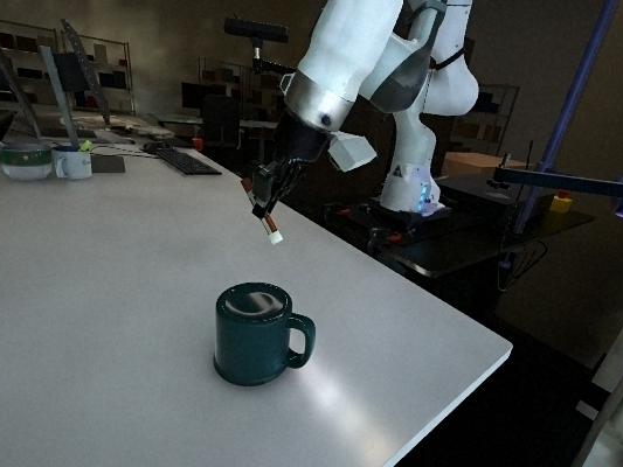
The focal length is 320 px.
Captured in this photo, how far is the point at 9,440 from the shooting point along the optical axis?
32.8 cm

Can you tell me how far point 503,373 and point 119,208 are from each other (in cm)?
187.1

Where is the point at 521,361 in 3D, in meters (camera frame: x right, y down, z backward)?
(1.055, 0.638, -1.532)

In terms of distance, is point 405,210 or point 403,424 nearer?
point 403,424

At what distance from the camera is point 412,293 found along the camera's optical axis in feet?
2.141

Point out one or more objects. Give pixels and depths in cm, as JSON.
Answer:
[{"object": "keyboard", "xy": [186, 165], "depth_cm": 141.6}, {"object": "monitor", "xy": [61, 67], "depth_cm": 113.1}, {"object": "white mug", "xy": [76, 164], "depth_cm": 109.6}, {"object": "dark teal cup", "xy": [241, 312], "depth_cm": 39.7}, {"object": "green banded soup mug", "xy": [36, 162], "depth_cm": 104.1}]

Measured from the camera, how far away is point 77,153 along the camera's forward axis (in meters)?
1.084

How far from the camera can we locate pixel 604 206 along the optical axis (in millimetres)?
1484

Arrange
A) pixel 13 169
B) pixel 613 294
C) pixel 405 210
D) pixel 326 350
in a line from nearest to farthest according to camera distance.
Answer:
1. pixel 326 350
2. pixel 405 210
3. pixel 13 169
4. pixel 613 294

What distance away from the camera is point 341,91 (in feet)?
1.315

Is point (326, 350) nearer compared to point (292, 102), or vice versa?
point (292, 102)

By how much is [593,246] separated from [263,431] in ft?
6.276

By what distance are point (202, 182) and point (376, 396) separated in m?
1.069

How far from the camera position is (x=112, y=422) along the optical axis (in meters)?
0.353

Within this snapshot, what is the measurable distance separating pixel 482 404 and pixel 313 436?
4.709 ft

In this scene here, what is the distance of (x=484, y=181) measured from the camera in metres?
1.364

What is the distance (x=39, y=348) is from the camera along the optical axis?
437mm

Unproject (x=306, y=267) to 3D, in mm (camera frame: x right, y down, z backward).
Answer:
(-8, 76, -710)
